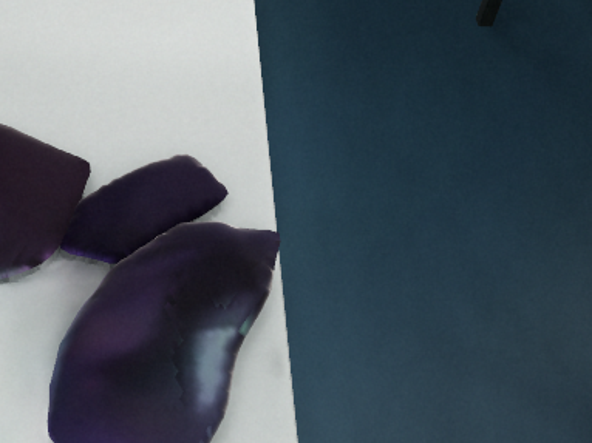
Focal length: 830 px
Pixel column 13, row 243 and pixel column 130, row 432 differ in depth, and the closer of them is pixel column 130, row 432.
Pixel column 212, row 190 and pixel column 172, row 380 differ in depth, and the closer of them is pixel column 172, row 380.
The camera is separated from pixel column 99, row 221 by 25.1 inches.
